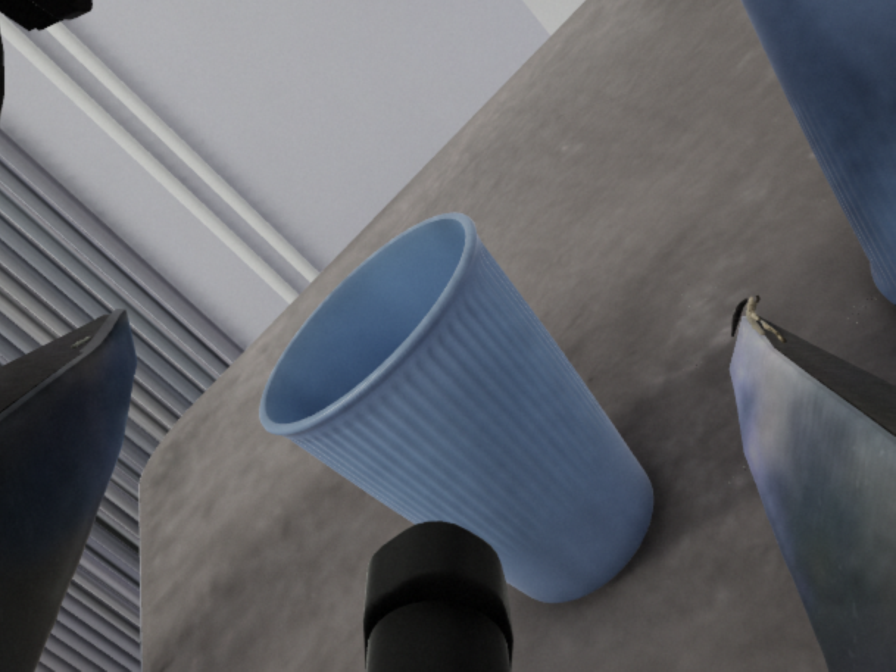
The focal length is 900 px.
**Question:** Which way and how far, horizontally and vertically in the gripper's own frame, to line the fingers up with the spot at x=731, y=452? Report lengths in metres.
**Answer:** 0.091 m right; 0.098 m down

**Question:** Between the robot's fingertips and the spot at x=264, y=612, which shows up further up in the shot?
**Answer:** the robot's fingertips

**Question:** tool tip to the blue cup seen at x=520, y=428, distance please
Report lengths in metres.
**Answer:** 0.108 m

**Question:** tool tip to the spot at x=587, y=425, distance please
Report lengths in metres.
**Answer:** 0.131 m

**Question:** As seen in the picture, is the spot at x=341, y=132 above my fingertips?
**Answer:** yes

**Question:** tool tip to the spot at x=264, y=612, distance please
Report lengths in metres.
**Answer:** 0.308 m

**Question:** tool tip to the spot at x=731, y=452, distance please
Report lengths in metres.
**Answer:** 0.166 m

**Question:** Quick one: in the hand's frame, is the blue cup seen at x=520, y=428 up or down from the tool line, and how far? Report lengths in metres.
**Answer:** 0.073 m down

